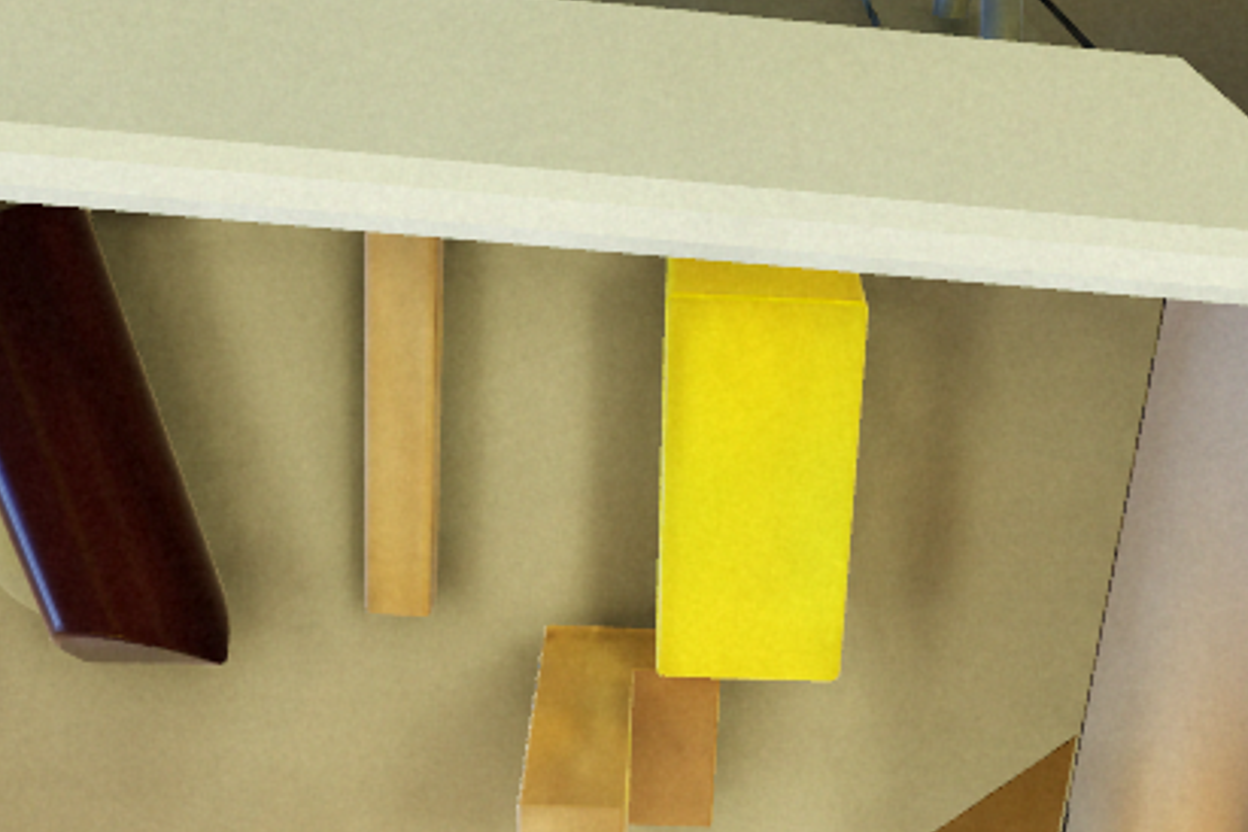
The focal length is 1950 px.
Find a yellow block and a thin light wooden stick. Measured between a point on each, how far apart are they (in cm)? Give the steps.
Yellow block: at (736, 469), depth ≈ 28.2 cm
Thin light wooden stick: at (387, 283), depth ≈ 28.5 cm
Offset in the image plane ≈ 5.8 cm
Depth offset = 28.5 - 28.2 = 0.3 cm
Straight-line distance = √(offset in the image plane² + depth offset²) = √(5.8² + 0.3²) = 5.8 cm
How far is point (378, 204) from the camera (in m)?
0.199
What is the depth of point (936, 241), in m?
0.203
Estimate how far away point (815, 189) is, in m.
0.204
